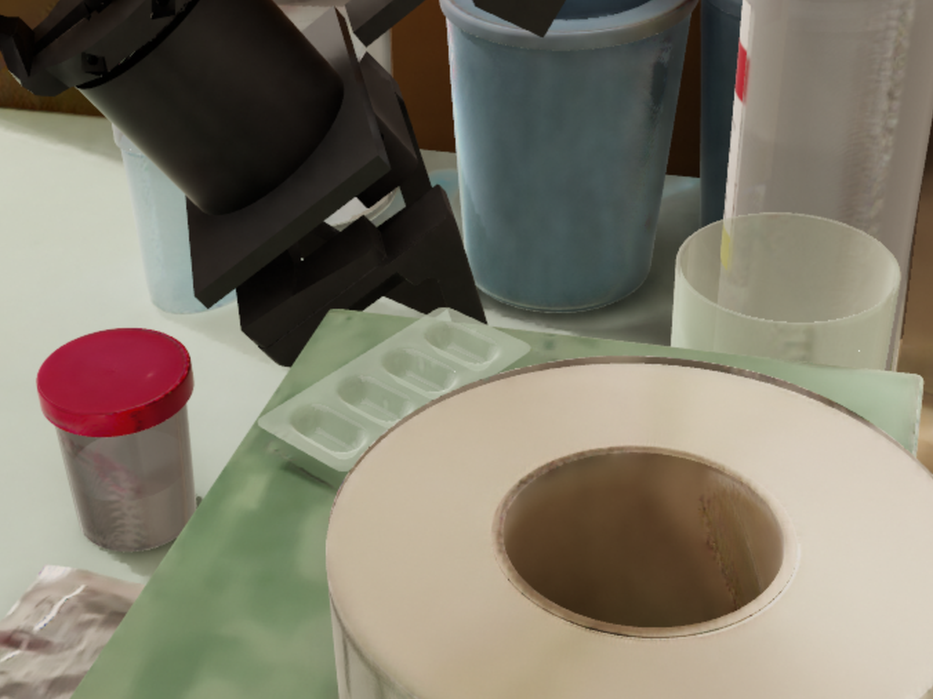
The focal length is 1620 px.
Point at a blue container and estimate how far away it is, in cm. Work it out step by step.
Pixel: (533, 230)
Endpoints: (457, 166), (667, 161)
Span in pixels = sqrt((667 - 457)^2 + (166 - 161)^2) = 210 px
Actual span ≈ 7.8 cm
Depth = focal length * actual span / span in pixels = 1620 * 7.8 / 210 = 60.2 cm
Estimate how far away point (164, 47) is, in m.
0.43
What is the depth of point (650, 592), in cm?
29.8
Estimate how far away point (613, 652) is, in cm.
24.2
